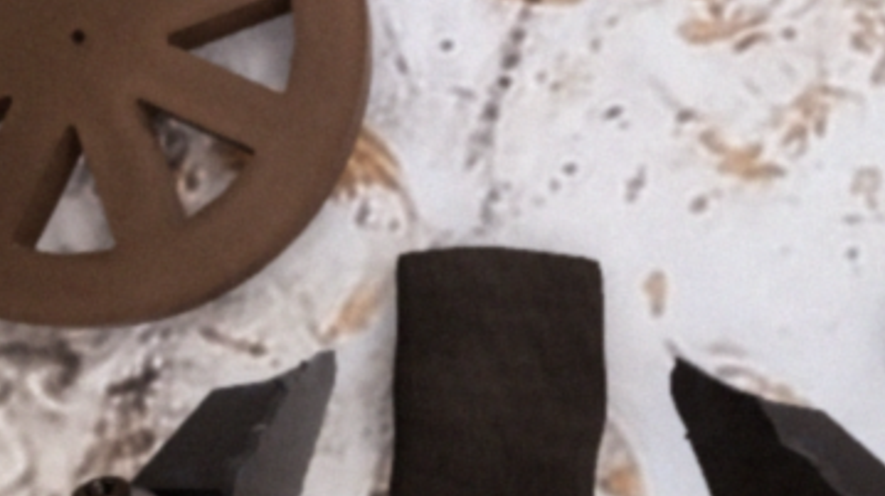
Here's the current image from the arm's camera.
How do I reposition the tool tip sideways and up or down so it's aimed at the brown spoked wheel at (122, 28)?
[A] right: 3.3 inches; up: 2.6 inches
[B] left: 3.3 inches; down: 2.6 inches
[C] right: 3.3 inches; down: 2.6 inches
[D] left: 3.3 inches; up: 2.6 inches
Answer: [D]
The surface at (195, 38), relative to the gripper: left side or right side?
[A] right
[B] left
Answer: [B]
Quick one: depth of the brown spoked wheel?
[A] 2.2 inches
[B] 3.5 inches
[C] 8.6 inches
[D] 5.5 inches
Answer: [D]
